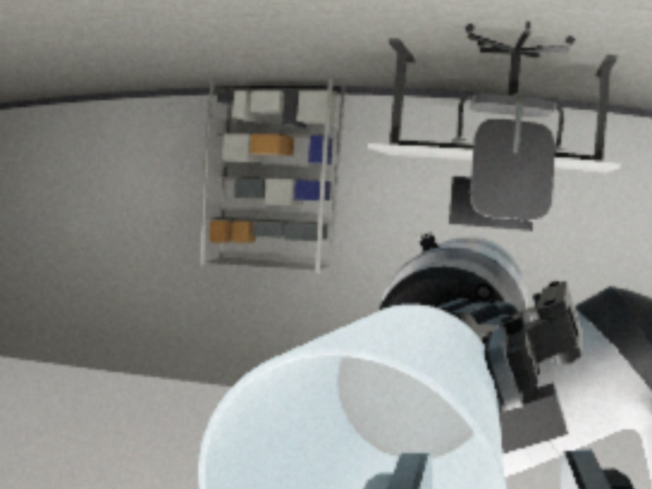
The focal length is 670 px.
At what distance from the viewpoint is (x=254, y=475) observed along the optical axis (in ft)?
0.599

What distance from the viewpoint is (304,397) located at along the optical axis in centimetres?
22.1

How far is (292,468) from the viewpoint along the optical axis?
204mm

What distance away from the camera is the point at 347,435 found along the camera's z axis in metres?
0.246

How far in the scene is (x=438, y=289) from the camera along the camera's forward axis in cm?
33.3

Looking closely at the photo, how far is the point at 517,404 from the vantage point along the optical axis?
0.686 ft

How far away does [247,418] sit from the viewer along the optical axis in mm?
176

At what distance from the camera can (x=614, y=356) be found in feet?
1.326
